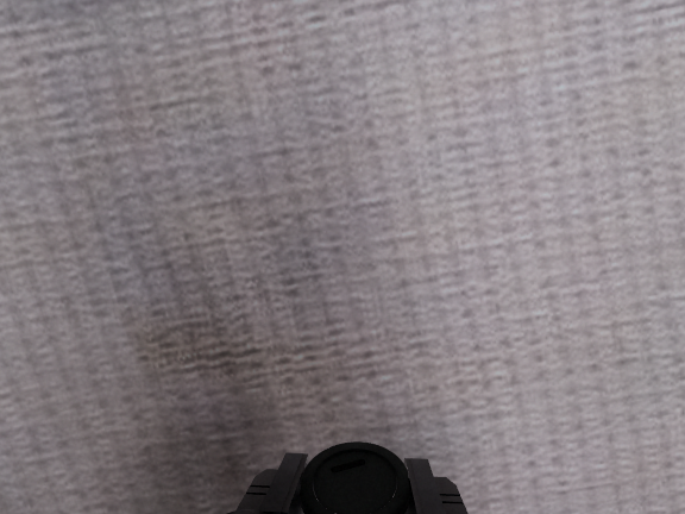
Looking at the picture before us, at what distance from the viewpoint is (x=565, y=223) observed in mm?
188

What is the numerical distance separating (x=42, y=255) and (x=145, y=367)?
61 millimetres

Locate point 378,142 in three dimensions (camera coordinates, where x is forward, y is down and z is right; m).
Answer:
(0.188, -0.045, 0.015)

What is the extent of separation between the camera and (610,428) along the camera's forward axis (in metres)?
0.20

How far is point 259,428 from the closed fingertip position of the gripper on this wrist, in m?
0.08

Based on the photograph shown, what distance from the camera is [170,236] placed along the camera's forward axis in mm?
197

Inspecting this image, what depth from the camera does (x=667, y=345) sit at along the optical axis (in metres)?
0.19

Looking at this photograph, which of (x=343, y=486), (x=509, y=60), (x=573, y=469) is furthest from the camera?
(x=573, y=469)

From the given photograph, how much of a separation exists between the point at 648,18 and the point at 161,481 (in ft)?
0.90

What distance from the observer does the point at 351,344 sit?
0.652 ft

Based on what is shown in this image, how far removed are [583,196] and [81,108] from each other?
201 millimetres

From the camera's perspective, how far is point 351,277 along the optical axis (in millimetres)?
195

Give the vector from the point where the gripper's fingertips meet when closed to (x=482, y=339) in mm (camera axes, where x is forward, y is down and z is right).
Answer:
(59, -35, 54)

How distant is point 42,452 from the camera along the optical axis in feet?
0.70

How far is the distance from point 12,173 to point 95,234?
0.132ft

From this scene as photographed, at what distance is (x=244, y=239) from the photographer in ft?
0.64

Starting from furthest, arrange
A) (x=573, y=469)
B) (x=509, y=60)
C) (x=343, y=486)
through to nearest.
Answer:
1. (x=573, y=469)
2. (x=509, y=60)
3. (x=343, y=486)

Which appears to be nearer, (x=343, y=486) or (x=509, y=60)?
(x=343, y=486)

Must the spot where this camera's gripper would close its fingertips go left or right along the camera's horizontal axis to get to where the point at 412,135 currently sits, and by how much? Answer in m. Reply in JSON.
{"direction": "right", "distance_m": 0.024}

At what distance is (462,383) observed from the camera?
0.20 metres

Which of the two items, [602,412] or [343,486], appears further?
[602,412]

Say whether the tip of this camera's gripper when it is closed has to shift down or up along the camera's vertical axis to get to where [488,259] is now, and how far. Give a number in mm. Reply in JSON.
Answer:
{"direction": "up", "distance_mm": 68}

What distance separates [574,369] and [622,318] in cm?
2.9

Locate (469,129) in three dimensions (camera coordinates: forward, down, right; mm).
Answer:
(185, -50, 50)

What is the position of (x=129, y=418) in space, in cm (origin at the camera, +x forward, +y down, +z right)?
(20.9, 6.9, -9.1)

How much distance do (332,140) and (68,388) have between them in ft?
0.50

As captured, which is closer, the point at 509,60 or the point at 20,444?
the point at 509,60
